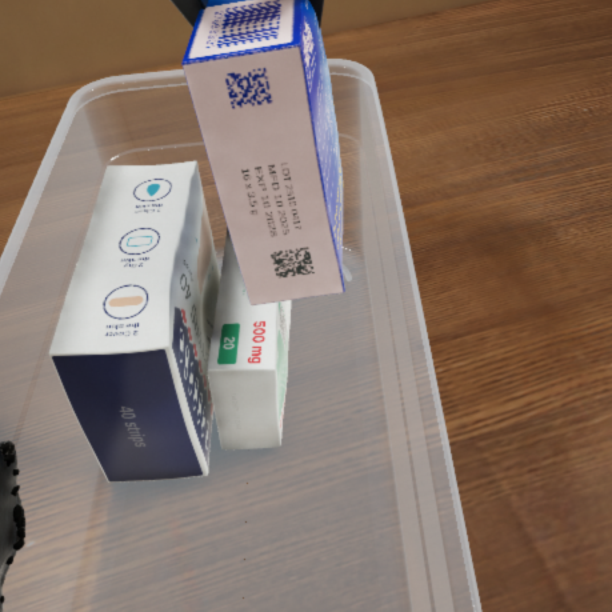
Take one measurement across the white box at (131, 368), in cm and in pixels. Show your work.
Actual size ≈ 12.7 cm
Edges: (125, 481), (143, 165)
Size in the image = √((143 - 125)² + (481 - 165)²) = 317 px
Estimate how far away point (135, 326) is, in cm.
24.2
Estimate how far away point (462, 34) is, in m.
0.570
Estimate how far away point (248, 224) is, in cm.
20.8
